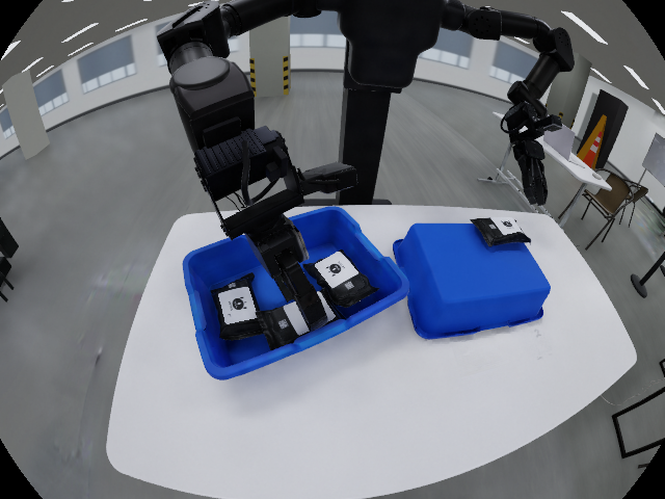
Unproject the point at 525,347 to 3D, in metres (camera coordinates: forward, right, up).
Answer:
(0.385, 0.368, -0.187)

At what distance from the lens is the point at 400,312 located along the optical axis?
1.455ft

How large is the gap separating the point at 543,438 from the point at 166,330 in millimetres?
1593

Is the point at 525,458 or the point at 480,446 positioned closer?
the point at 480,446

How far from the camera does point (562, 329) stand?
1.333 ft

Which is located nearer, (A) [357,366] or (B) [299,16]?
(A) [357,366]

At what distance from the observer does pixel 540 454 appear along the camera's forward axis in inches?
27.49

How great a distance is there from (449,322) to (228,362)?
354 mm

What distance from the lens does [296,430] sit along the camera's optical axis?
29.8cm

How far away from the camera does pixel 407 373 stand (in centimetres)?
36.4

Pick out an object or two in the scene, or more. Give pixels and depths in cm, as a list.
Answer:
- black package (236, 308): 39.2 cm
- blue bin (478, 294): 37.6 cm

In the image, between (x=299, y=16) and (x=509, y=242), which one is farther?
(x=299, y=16)

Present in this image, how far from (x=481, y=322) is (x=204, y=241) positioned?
0.587m

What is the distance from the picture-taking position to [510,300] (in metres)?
0.382

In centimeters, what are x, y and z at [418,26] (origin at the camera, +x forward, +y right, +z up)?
(45.4, 20.8, 54.1)

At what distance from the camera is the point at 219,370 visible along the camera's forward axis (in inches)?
10.97

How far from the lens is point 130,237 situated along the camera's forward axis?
1.593 metres

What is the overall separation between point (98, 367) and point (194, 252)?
128.5 cm
